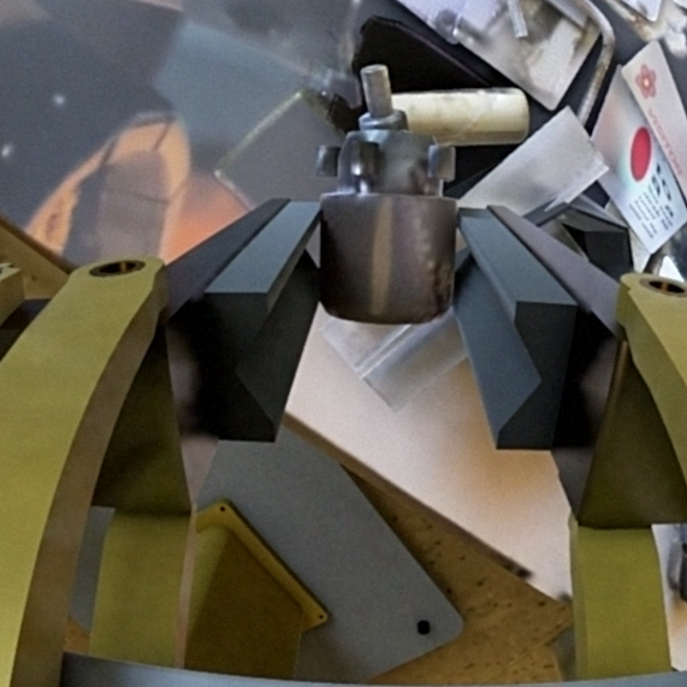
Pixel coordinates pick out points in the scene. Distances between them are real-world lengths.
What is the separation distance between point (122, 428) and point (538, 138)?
13.8 centimetres

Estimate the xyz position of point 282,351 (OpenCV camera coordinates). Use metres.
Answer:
(-0.009, 0.001, 0.088)

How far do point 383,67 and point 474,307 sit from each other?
50 mm

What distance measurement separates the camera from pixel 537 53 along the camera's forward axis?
17.6 cm

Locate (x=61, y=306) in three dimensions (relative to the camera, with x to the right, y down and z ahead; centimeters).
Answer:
(-2.4, -0.4, 4.6)

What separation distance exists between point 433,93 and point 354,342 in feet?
0.263

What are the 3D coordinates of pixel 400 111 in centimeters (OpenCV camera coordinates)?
(1.1, -4.8, 11.4)

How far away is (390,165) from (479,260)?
0.031 metres

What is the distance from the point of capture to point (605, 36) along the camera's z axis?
171 mm

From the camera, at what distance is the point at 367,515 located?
61.4 centimetres

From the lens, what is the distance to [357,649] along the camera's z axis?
2.182ft

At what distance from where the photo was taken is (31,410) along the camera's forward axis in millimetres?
30

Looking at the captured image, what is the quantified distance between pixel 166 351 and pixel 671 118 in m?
0.197

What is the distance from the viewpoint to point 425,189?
0.372 feet

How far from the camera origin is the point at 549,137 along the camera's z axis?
0.497ft

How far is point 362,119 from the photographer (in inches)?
4.49

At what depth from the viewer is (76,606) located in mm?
673
